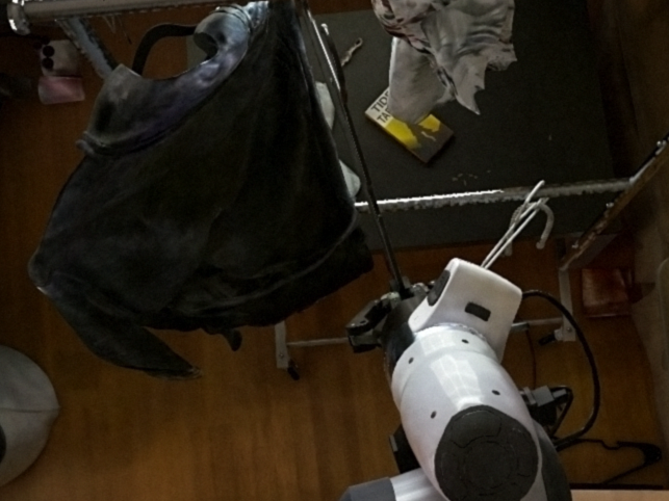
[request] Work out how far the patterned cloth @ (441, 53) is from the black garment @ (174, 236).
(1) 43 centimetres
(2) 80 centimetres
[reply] (1)
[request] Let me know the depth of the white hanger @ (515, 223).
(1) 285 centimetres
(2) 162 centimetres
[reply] (2)
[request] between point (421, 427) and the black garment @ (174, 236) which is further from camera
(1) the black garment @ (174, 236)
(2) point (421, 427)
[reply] (1)
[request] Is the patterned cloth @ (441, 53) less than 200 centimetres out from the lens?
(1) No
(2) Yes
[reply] (2)
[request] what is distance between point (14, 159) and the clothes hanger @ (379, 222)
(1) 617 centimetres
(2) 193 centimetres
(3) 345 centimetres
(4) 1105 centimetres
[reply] (2)
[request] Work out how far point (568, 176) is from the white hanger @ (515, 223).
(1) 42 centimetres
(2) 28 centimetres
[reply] (1)
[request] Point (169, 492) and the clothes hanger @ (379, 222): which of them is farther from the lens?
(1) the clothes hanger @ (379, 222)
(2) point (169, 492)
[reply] (2)
